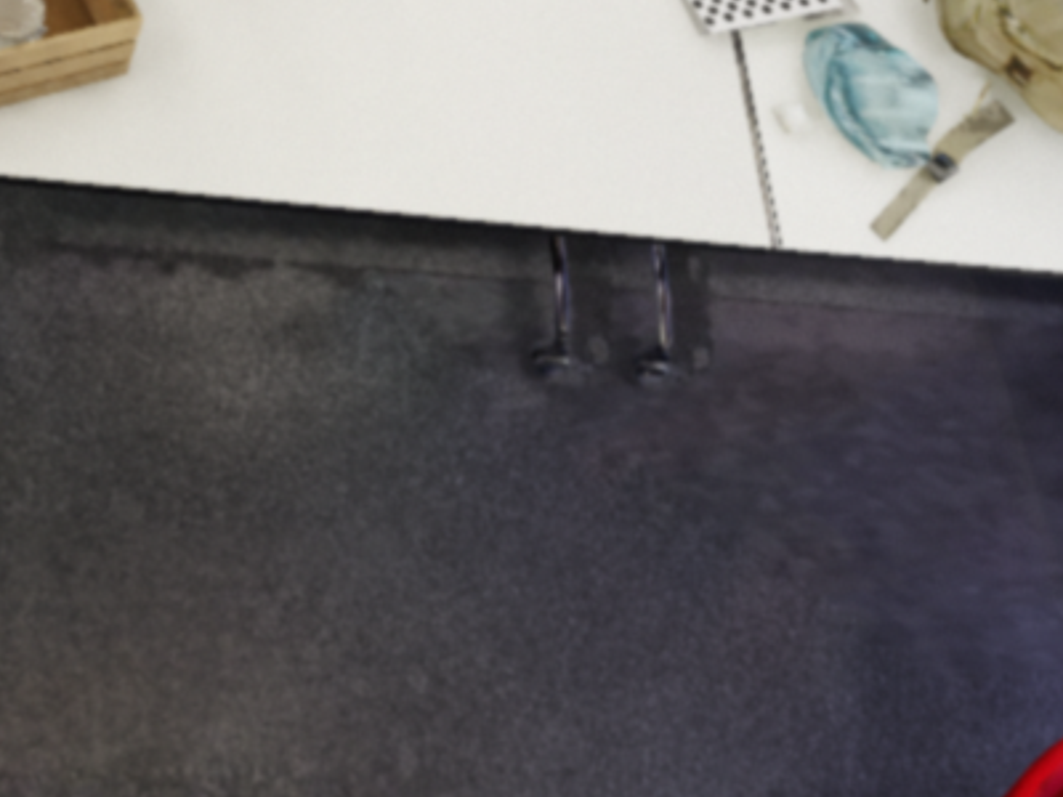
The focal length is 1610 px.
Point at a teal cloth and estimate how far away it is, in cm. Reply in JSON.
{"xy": [857, 75], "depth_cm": 275.4}
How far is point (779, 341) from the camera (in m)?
3.47
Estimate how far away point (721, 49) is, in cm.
278.1
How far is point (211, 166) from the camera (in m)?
2.36
